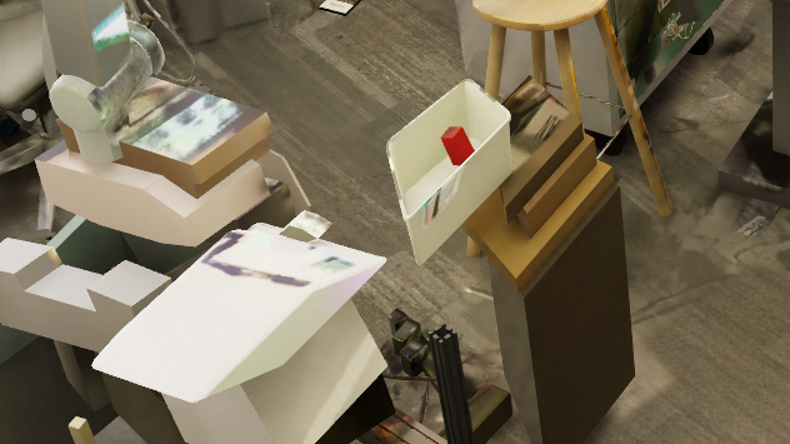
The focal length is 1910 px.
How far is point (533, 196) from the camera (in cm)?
395.0
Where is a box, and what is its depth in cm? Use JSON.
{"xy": [521, 267], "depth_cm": 389.9}
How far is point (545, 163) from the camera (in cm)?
395.6
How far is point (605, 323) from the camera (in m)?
4.27
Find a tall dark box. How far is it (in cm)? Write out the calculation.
Pixel: (580, 360)
Edge pixels: (499, 341), (631, 330)
Size in pixels = sqrt((631 - 499)^2 + (341 - 330)^2) = 132 px
Real size ≈ 30.4 cm
Depth = focal length * real size / size in pixels = 1910 * 30.4 / 132 = 439.9 cm
